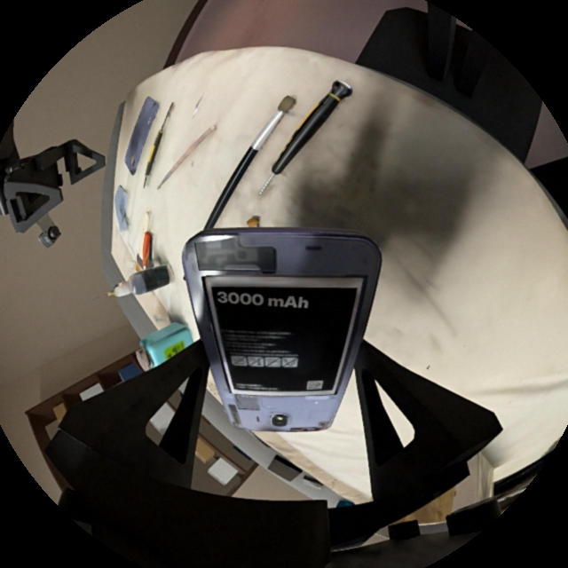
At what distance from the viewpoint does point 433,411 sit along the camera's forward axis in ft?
0.136

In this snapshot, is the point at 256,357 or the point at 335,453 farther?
the point at 335,453

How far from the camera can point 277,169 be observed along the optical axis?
0.561 feet

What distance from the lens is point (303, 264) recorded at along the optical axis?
0.260 ft

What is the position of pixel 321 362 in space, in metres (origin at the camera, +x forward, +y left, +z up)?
(0.104, -0.019, -0.039)

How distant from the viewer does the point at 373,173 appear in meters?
0.144

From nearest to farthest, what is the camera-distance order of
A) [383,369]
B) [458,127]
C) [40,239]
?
[383,369]
[458,127]
[40,239]

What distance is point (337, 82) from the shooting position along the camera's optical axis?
113 millimetres

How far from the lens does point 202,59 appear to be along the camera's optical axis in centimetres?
17.3

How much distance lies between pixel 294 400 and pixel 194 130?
0.310 meters

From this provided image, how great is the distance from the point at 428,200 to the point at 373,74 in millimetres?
117

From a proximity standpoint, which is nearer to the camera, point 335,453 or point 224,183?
point 224,183

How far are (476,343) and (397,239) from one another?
0.387ft

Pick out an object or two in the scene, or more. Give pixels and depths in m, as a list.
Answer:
- needle-tip bottle (151,275): 0.287 m
- black handled brush (287,100): 0.145 m
- yellow black screwdriver (303,134): 0.146 m
- blue-grey phone back cover (135,143): 0.294 m

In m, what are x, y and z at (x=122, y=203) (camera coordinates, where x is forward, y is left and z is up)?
(0.365, 0.353, 0.176)

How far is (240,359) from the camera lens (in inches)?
4.05

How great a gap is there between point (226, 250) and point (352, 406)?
0.234 m

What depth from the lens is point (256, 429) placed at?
0.144 m
